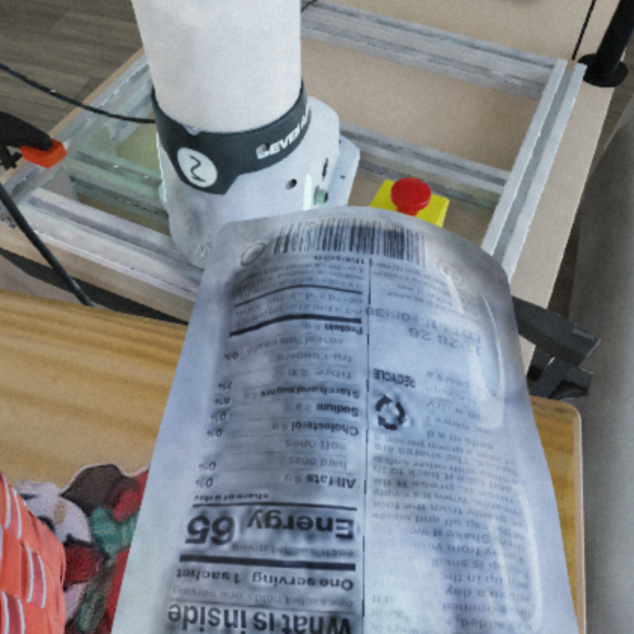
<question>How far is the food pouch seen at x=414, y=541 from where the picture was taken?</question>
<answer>9.4 cm</answer>
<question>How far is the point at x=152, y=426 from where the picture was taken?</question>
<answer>23.2 cm</answer>
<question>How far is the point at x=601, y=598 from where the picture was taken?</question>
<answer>73.2 cm</answer>
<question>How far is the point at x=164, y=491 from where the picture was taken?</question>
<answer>10.8 cm</answer>
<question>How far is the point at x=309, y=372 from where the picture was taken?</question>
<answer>10.9 cm</answer>
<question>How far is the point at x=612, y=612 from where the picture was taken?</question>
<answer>71.8 cm</answer>
